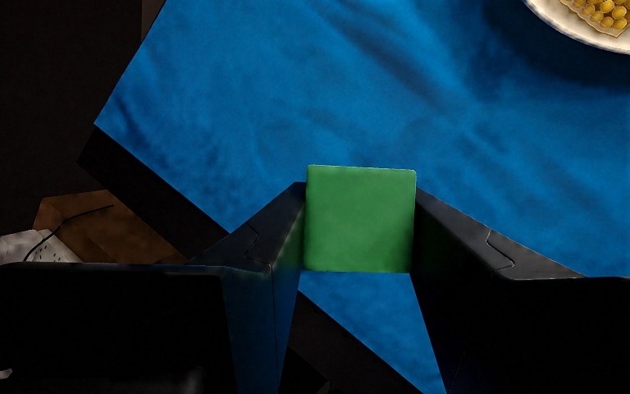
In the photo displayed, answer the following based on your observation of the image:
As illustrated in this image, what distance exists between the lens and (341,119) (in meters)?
0.256

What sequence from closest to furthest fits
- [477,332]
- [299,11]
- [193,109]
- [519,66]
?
[477,332], [519,66], [299,11], [193,109]

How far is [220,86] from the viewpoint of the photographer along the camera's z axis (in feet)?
0.887

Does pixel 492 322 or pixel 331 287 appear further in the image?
pixel 331 287

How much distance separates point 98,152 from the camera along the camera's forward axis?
307 millimetres

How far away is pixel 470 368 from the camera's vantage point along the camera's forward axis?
0.227ft

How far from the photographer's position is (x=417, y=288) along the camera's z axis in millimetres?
93

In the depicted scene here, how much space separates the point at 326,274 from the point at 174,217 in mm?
140

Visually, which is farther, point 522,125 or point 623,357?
point 522,125

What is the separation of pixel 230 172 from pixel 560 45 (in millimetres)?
242

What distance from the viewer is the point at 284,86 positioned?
26.1cm

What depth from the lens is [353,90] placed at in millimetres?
252

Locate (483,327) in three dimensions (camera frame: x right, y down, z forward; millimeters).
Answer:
(31, 24, 64)

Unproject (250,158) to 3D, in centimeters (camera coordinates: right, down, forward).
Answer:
(-5.1, -3.0, 27.4)

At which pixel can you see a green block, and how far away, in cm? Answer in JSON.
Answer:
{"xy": [367, 215], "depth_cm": 9.1}

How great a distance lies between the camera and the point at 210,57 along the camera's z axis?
0.270 metres

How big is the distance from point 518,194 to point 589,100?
72 millimetres

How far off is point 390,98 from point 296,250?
0.190 meters
